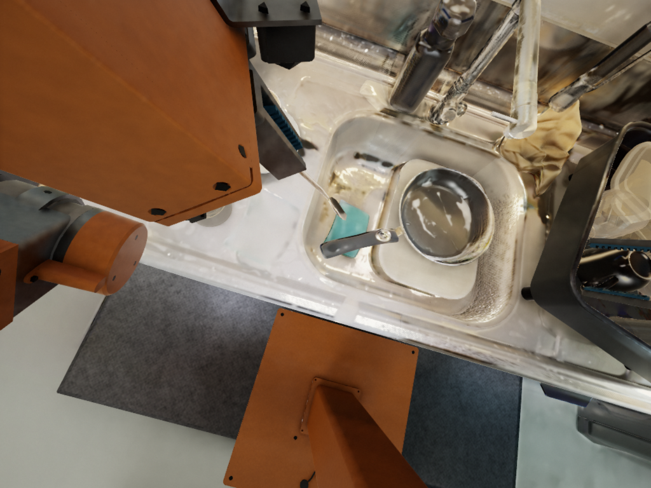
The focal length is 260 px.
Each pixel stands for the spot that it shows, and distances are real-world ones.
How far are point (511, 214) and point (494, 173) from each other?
10.1 centimetres

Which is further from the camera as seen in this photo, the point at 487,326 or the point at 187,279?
the point at 187,279

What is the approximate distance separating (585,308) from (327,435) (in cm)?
56.0

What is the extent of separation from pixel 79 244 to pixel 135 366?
1215 mm

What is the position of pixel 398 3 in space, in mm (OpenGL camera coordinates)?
(126, 412, -452)

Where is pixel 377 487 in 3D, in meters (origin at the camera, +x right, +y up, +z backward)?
(0.076, -0.358, -0.388)

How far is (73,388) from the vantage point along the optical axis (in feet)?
3.44

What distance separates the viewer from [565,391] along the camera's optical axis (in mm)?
514

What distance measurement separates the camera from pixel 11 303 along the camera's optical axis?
159 millimetres

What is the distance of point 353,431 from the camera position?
57.9cm

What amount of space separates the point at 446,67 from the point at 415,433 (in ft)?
4.51

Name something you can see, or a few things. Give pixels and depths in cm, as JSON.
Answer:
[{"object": "spoon", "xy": [337, 209], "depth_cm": 29.5}, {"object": "tap", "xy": [523, 99], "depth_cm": 28.4}, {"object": "dark cylinder", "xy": [434, 54], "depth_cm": 41.4}, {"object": "frying pan", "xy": [440, 202], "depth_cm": 57.5}]

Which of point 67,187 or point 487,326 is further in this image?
point 487,326

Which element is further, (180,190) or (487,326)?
(487,326)

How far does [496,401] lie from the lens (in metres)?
1.26

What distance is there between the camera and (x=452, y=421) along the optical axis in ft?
3.98

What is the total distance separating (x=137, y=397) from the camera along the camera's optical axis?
1069 mm

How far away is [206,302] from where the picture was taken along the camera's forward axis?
1.19 m
